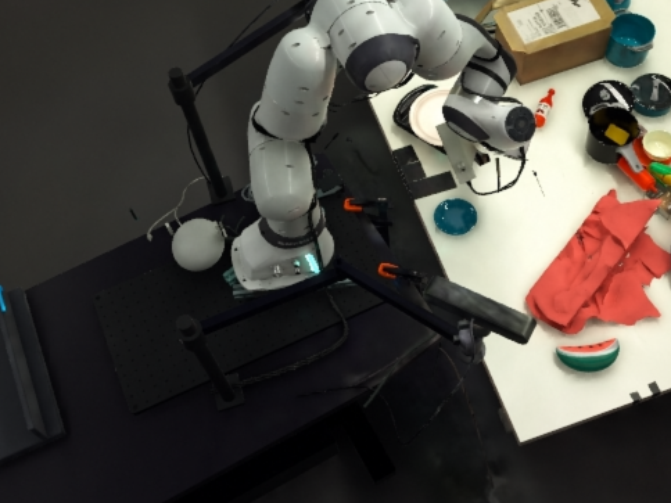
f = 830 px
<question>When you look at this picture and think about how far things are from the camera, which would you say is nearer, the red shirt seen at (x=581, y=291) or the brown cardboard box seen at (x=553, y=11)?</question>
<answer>The red shirt</answer>
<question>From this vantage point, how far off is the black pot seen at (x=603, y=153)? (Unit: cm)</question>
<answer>186 cm</answer>
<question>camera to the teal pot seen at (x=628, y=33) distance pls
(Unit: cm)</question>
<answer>207 cm</answer>
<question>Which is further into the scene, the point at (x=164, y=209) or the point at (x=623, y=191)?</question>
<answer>The point at (x=164, y=209)</answer>
